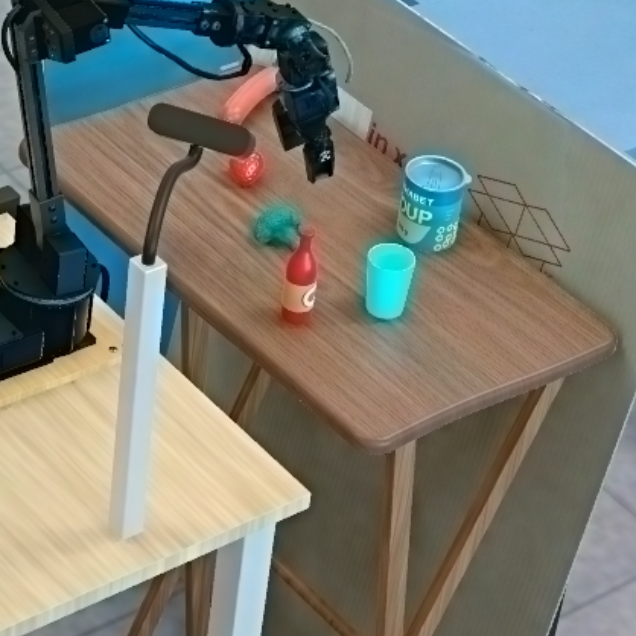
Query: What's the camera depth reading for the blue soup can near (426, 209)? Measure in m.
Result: 2.70 metres
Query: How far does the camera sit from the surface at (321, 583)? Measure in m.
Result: 3.11 metres
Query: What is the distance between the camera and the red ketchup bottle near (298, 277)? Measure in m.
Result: 2.57 metres
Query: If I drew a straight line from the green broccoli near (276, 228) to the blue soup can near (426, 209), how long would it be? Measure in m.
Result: 0.16 metres
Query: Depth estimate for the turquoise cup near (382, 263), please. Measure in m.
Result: 2.64 metres
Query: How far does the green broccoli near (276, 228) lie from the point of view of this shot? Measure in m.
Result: 2.71 metres
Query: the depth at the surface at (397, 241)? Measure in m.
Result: 2.75 metres
